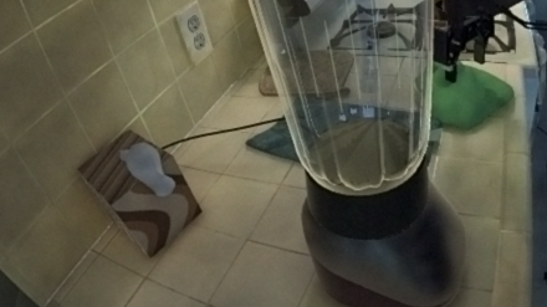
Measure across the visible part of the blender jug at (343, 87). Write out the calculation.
Actual size ≈ 11.2 cm
Edge pixels: (277, 90), (431, 85)
Size in the image = sqrt((431 - 277)^2 + (90 - 85)^2) = 154 px
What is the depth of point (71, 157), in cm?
52.3
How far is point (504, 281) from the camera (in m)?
0.39
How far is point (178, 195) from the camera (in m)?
0.54
